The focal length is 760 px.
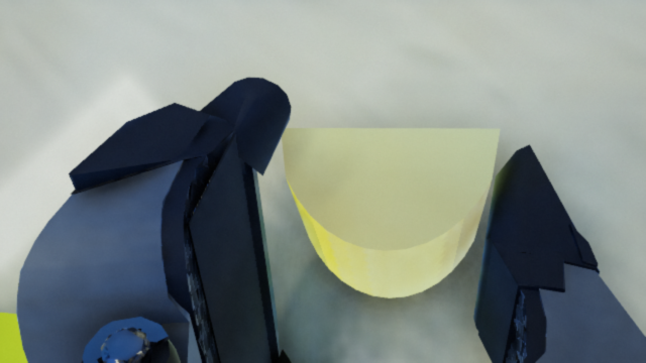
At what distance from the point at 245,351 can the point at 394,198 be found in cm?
3.3

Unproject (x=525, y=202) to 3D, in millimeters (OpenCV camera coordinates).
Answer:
(30, 3, 113)

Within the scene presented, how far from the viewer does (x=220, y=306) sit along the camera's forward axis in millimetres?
102

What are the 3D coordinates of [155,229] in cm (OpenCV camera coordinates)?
(-1.9, 0.5, 8.6)

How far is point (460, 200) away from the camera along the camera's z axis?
0.370 feet

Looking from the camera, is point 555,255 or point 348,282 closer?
point 555,255

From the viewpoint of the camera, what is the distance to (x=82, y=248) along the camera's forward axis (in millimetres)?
86

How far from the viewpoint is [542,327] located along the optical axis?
0.321ft

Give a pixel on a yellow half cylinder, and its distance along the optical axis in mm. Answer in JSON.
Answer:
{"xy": [409, 210], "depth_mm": 113}

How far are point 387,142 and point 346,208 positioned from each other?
0.041 feet

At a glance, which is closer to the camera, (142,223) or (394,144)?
(142,223)

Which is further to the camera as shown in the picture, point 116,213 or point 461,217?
point 461,217

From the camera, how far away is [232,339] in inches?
4.29

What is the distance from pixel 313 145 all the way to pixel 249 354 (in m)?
0.034

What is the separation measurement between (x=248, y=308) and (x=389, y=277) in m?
0.025

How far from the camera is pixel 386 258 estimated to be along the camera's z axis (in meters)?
0.115

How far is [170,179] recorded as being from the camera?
3.54 inches

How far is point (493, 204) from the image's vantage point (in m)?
0.117
